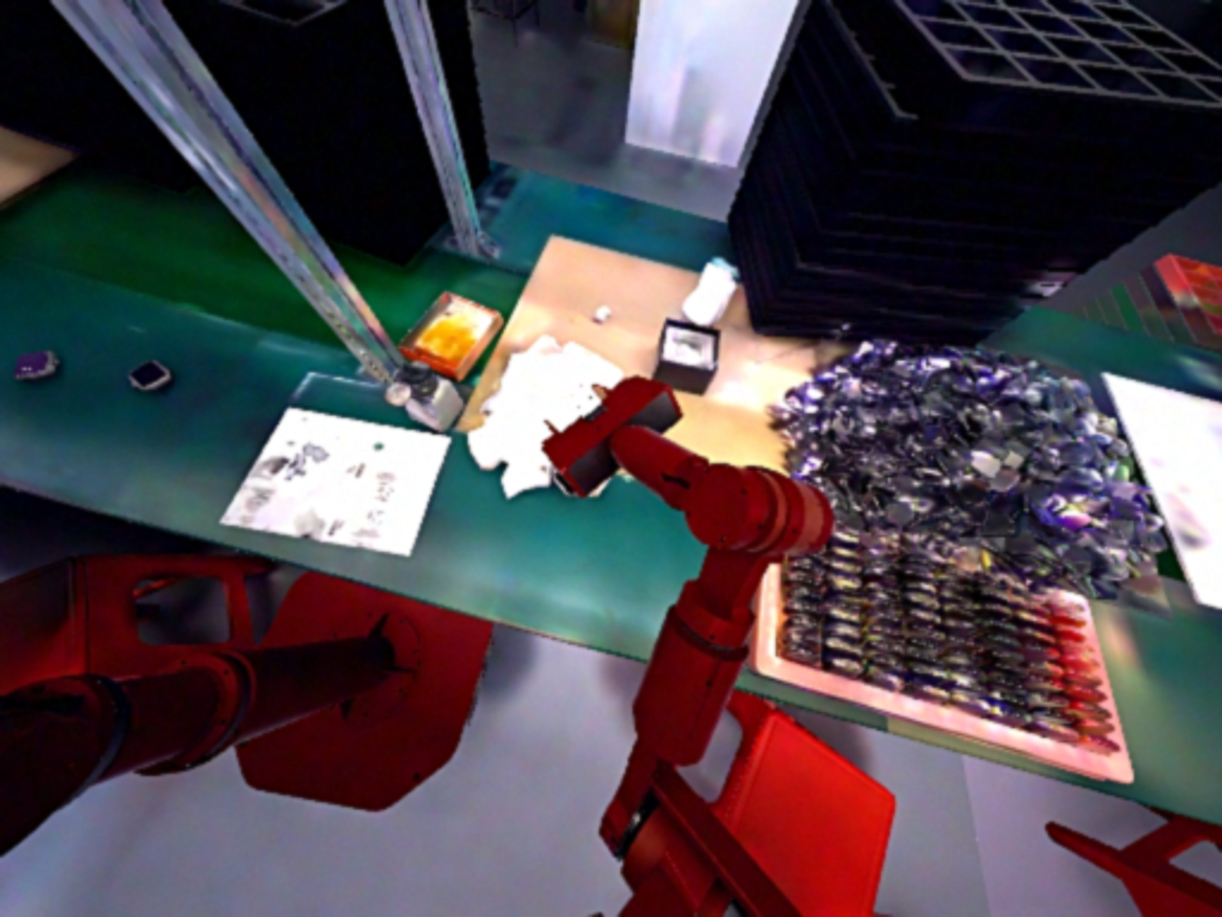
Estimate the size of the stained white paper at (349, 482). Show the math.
Real size: about 26.8 cm
Edges: (255, 465), (429, 497)
Size in pixels = sqrt((429 - 255)^2 + (497 - 465)^2) = 177 px
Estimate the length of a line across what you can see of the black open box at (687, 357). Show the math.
Real size: about 12.4 cm
Edges: (680, 391), (694, 325)
Size in pixels = sqrt((694 - 680)^2 + (391 - 325)^2) = 67 px
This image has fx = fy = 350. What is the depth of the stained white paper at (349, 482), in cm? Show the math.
Distance from the camera = focal length * real size / size in pixels = 350 * 26.8 / 177 = 53.0 cm
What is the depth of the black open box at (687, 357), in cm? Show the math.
Distance from the camera = focal length * real size / size in pixels = 350 * 12.4 / 67 = 64.8 cm
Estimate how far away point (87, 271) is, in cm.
65.5
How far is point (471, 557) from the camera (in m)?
0.524
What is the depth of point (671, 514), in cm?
58.0
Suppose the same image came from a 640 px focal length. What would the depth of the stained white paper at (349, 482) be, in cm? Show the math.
Distance from the camera = focal length * real size / size in pixels = 640 * 26.8 / 177 = 96.9 cm
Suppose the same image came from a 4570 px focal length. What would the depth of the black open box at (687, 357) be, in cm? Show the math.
Distance from the camera = focal length * real size / size in pixels = 4570 * 12.4 / 67 = 845.8 cm
